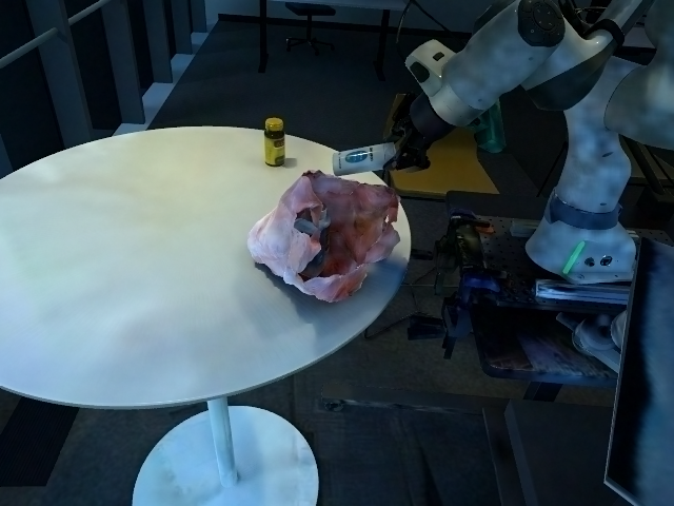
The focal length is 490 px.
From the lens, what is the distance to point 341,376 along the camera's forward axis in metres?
2.041

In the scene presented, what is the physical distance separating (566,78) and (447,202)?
62.6 cm

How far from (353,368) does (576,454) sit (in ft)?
2.878

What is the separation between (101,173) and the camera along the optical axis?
1127 millimetres

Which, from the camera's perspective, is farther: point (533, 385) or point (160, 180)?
point (533, 385)

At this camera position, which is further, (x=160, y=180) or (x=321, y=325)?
(x=160, y=180)

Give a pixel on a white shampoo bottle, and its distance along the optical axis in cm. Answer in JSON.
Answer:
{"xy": [367, 158], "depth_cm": 87.1}

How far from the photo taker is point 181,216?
1.007 m

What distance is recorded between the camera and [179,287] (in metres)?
0.838

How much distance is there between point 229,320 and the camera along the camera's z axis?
2.566 feet

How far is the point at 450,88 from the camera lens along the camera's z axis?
0.667 metres

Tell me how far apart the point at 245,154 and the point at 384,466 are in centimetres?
118.7

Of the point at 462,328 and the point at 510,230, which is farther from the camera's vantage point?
the point at 510,230

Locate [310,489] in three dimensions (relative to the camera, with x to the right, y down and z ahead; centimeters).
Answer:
(-8.9, 78.8, 164.0)

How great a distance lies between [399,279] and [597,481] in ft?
3.705

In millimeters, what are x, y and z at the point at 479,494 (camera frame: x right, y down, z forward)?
(488, 827, 1683)

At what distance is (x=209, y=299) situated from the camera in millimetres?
818

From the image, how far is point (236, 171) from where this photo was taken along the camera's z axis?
1170 mm
